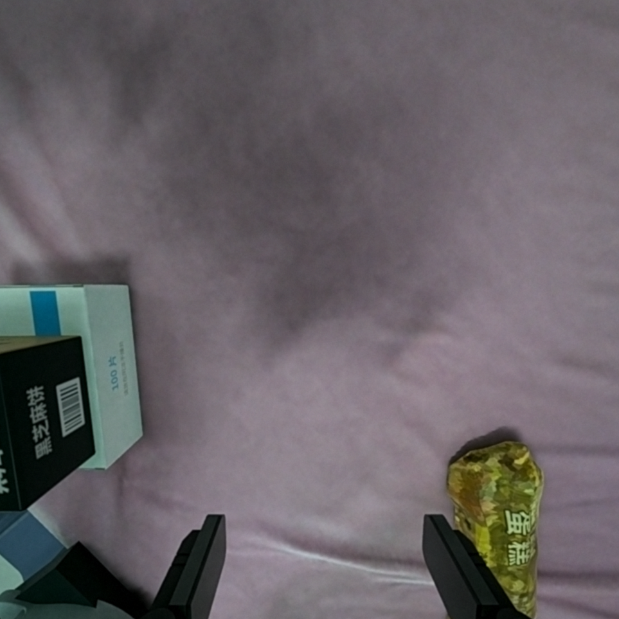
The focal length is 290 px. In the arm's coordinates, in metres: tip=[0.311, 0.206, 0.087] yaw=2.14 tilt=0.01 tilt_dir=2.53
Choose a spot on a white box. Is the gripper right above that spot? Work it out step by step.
White box: pixel (112, 403)
Spot straight below the gripper: (313, 410)
Offset right in the picture ≈ -0.147 m
Offset up in the picture ≈ 0.021 m
Picture right, in the arm's axes = (cos(yaw), sin(yaw)) = (cos(2.14), sin(2.14)) = (-0.539, 0.842)
Picture up, in the arm's axes = (-sin(yaw), cos(yaw)) = (-0.842, -0.539)
Move = offset right × picture right + offset up × picture up = -0.147 × (-0.539, 0.842) + 0.021 × (-0.842, -0.539) = (0.062, -0.135) m
Goal = tip + move = (0.311, 0.206) + (0.062, -0.135) = (0.373, 0.071) m
Distance to move = √(0.062² + (-0.135)²) = 0.149 m
Lined up (within 0.02 m)? 0.149 ≥ 0.02, so no
